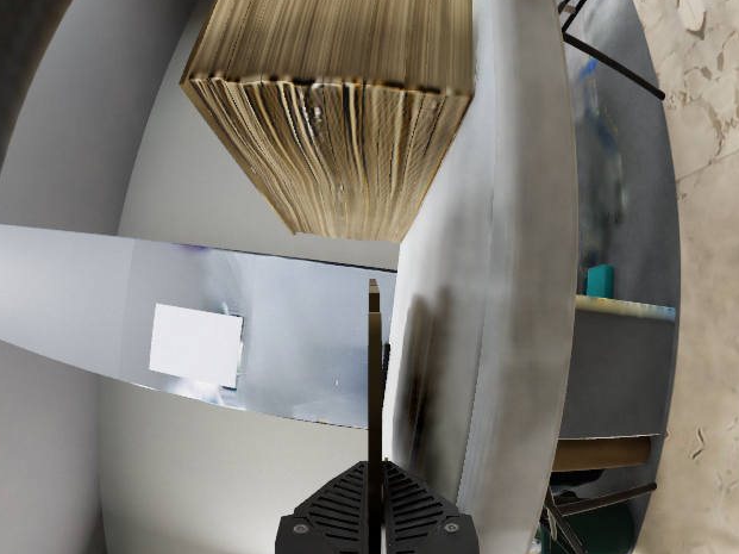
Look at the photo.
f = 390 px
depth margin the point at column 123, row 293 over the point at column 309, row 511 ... 652 millimetres
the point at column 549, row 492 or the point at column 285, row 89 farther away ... The point at column 549, row 492
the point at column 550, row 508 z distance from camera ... 434 millimetres
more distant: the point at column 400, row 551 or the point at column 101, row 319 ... The point at column 101, row 319
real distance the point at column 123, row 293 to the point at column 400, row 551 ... 885 millimetres
